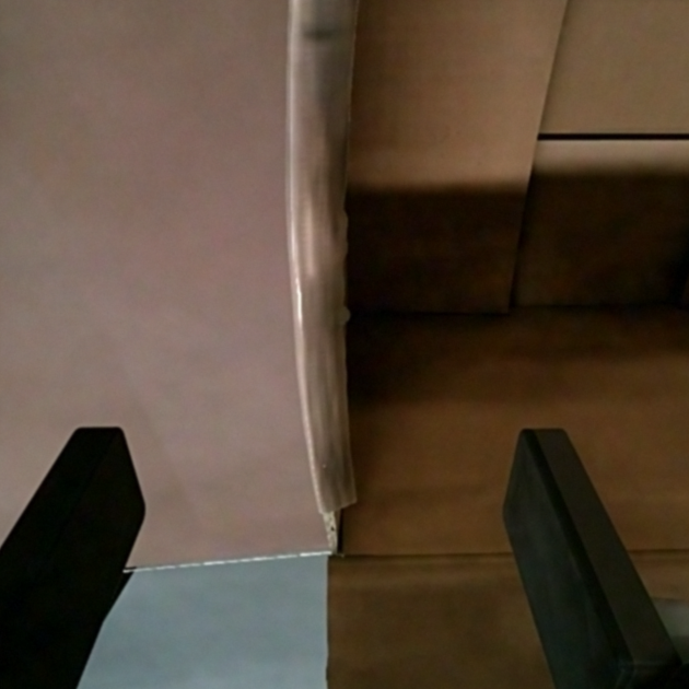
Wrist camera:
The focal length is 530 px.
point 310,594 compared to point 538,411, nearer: Point 538,411.
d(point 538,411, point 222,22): 26.2 centimetres.
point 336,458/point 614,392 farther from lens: Point 614,392.
